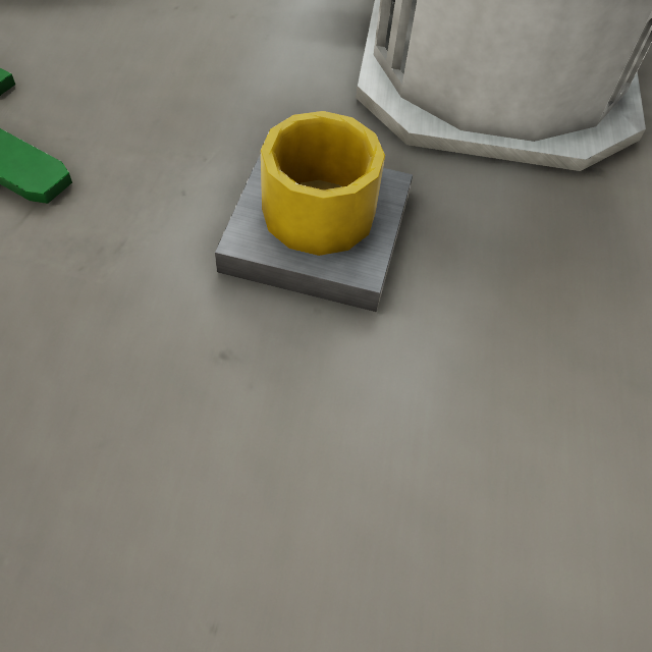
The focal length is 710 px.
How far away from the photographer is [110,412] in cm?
23.3

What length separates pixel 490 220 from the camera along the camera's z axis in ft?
0.951

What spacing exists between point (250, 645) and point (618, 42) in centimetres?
25.2

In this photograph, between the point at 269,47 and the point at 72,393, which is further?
the point at 269,47

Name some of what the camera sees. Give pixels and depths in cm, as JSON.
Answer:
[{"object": "holder", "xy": [315, 206], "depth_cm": 23.7}]

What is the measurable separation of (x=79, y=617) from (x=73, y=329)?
9.8 cm

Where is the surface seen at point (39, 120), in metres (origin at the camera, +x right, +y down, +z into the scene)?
(-0.124, -0.089, 0.306)

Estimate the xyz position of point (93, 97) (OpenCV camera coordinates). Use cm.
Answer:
(-10.4, -10.3, 31.7)

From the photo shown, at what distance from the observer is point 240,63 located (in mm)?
336

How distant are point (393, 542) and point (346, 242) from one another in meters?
0.105

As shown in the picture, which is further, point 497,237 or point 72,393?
point 497,237

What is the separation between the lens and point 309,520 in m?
0.217

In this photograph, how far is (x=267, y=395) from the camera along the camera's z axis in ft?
0.786

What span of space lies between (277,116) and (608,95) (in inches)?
5.60

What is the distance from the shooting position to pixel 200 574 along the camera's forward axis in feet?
0.677

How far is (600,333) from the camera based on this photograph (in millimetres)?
262

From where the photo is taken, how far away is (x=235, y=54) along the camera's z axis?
0.339m

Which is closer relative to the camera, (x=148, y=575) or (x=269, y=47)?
(x=148, y=575)
